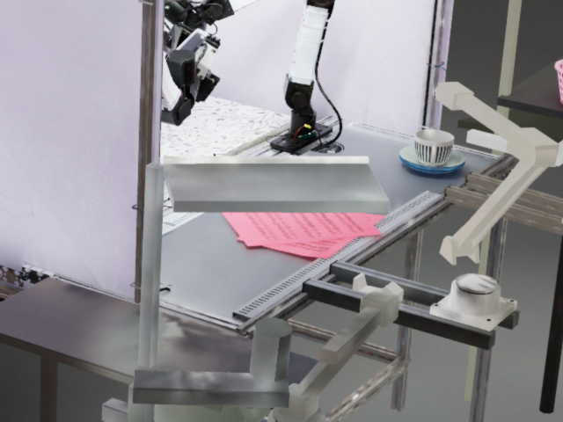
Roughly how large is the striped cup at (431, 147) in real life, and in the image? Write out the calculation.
Real span ~ 9.0 cm
Endpoints: (414, 147), (453, 147)
Apparent span = 453 - 414 = 39 px
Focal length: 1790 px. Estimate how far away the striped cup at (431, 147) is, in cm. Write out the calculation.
Depth = focal length * real span / apparent span = 1790 * 9.0 / 39 = 413.1 cm
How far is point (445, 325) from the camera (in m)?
3.340
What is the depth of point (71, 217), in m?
3.425
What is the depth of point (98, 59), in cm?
327.6
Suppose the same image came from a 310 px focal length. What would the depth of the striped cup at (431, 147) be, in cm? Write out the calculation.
Depth = focal length * real span / apparent span = 310 * 9.0 / 39 = 71.5 cm
